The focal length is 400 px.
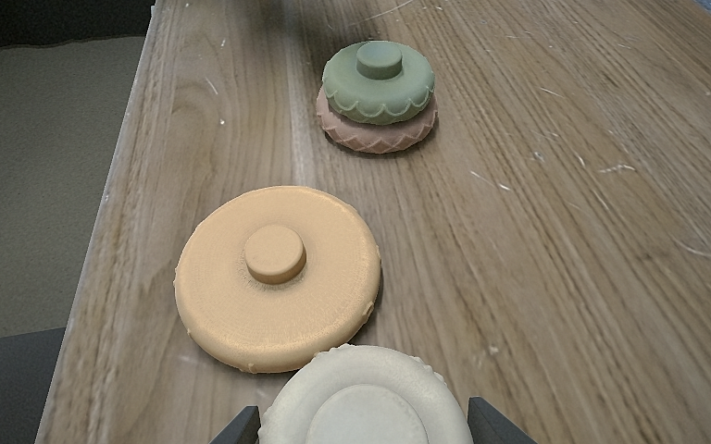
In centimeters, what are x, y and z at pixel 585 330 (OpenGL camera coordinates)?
(10.2, -4.8, -17.9)

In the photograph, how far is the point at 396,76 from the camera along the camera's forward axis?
0.747 ft

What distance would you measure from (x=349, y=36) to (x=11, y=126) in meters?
1.808

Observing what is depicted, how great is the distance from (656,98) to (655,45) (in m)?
0.067

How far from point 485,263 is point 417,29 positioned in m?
0.213

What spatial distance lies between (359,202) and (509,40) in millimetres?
196

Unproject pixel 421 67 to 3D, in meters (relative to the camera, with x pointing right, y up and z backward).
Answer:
(0.038, 0.090, -0.234)

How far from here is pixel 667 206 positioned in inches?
8.58

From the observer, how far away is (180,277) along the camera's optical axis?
0.177 meters

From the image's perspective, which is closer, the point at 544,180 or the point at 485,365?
the point at 485,365

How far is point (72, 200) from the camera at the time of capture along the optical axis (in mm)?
1330

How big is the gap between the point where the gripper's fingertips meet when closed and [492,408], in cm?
3.2

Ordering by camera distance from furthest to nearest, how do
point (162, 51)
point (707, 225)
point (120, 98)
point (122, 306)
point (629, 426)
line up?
point (120, 98) > point (162, 51) > point (707, 225) > point (122, 306) > point (629, 426)

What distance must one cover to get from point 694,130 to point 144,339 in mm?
332

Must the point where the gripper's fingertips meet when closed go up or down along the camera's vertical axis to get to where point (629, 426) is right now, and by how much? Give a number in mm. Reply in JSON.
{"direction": "down", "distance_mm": 29}

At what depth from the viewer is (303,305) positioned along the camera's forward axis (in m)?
0.167

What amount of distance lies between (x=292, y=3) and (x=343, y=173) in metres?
0.201

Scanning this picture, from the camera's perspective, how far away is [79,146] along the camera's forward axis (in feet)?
4.835

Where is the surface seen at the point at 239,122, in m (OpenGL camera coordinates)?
(-0.075, 0.064, -0.259)

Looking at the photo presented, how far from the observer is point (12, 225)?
127.4 centimetres

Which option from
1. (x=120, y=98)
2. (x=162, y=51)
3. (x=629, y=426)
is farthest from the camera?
(x=120, y=98)

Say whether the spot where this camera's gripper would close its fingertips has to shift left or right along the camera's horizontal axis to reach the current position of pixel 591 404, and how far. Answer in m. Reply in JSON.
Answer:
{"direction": "right", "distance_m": 0.092}

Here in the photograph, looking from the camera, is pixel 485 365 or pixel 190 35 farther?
pixel 190 35

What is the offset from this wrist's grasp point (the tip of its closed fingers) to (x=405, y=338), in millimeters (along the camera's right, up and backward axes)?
(20, -1, -75)

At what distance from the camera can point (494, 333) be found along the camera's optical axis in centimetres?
17.8

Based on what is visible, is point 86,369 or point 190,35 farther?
point 190,35

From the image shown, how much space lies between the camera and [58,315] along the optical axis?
1.100m
